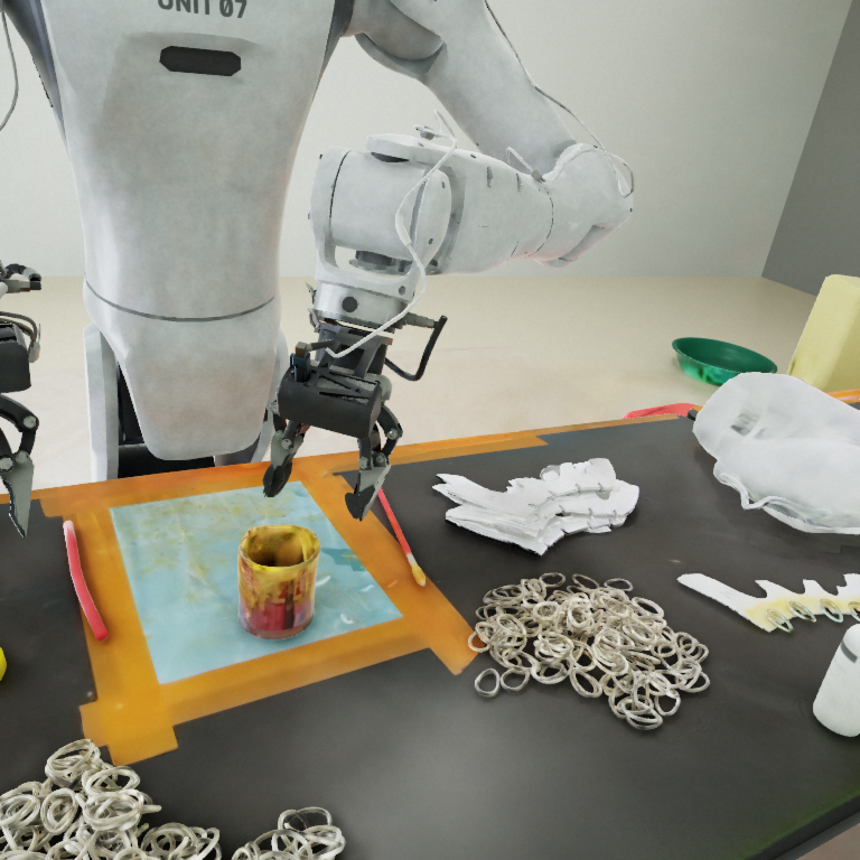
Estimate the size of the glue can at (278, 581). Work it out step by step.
Actual size ≈ 9.5 cm
Edges: (278, 525), (278, 639)
Size in pixels = 639 - 525 = 114 px
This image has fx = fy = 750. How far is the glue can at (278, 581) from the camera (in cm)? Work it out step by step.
Depth = focal length × actual size / size in pixels = 750 × 9.5 / 114 = 62.5 cm
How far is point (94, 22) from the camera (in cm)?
62.5
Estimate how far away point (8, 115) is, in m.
0.638
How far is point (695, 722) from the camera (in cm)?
60.7
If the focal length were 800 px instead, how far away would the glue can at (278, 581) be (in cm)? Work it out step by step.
Depth = focal length × actual size / size in pixels = 800 × 9.5 / 114 = 66.7 cm
